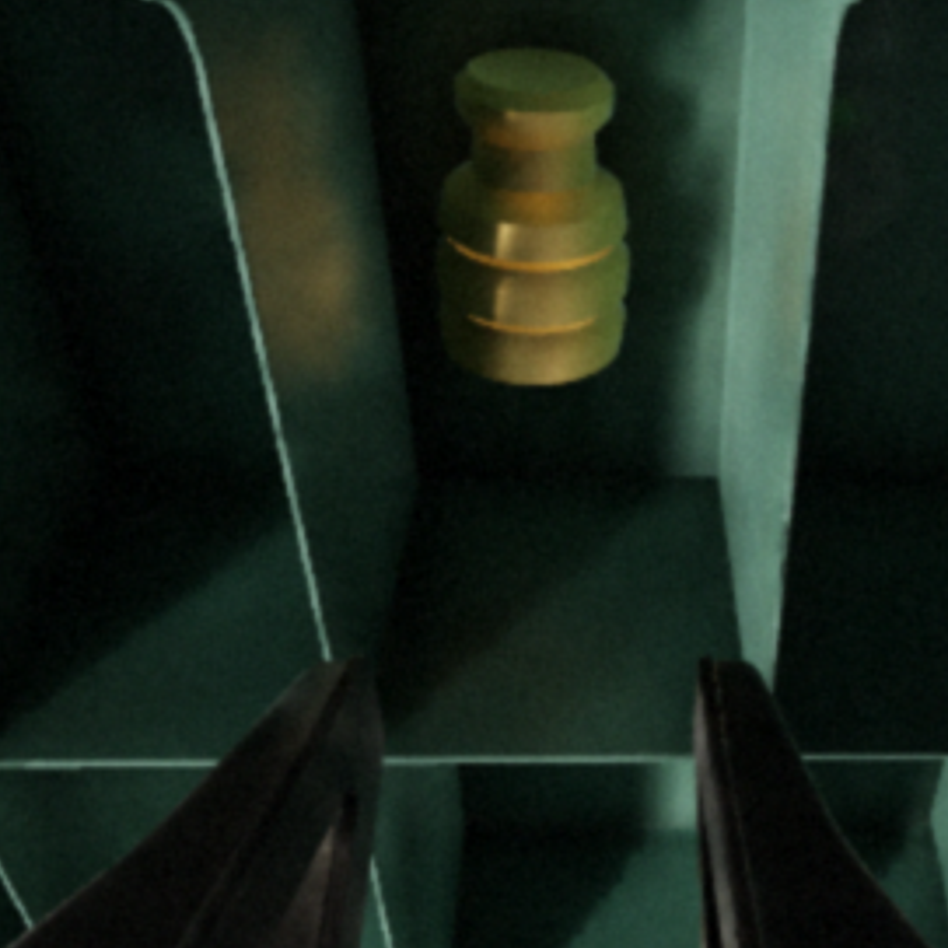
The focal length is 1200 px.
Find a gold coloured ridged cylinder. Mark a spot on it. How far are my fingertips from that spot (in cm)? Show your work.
Where the fingertips would meet: pixel (530, 718), depth ≈ 12.5 cm
Gold coloured ridged cylinder: pixel (526, 264), depth ≈ 16.7 cm
Ahead = object depth − fingertip depth = 16.7 − 12.5 = 4.2 cm
Right of the fingertips ≈ -0.5 cm
Down from the fingertips ≈ -5.5 cm
Straight-line distance = √(ahead² + right² + down²) = √(4.2² + (-0.5)² + (-5.5)²) = 6.9 cm
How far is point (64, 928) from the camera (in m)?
0.08
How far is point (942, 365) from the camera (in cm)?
21.4
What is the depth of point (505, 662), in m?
0.19
